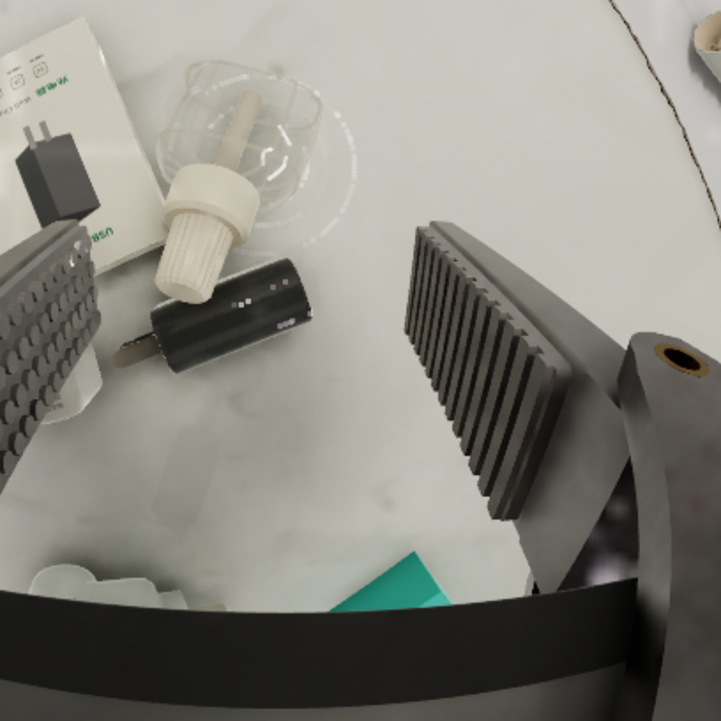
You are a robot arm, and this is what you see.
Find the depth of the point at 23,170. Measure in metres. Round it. ~0.12 meters
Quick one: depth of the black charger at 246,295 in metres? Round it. ~0.14 meters
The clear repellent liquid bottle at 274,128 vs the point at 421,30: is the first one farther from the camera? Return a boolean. False
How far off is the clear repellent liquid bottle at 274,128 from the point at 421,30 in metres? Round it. ~0.09 meters
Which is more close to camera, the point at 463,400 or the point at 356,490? The point at 463,400
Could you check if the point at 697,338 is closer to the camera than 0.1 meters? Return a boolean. False
